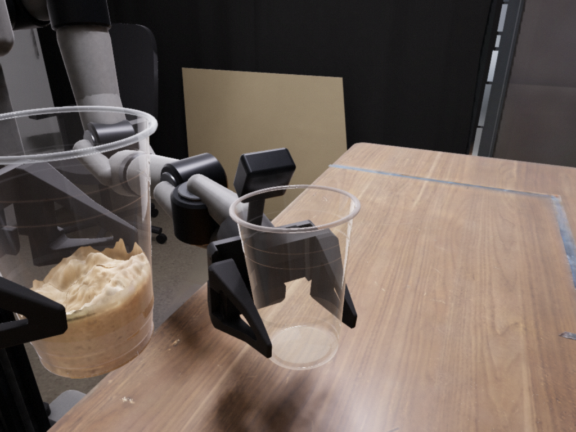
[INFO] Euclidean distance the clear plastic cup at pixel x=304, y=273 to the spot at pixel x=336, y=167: 75 cm.
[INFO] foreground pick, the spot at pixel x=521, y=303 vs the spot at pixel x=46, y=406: The spot at pixel x=521, y=303.
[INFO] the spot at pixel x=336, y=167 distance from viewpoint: 103 cm.
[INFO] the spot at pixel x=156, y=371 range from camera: 46 cm.
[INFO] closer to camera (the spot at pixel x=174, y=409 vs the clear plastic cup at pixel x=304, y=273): The clear plastic cup at pixel x=304, y=273.
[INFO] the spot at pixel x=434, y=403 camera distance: 42 cm.
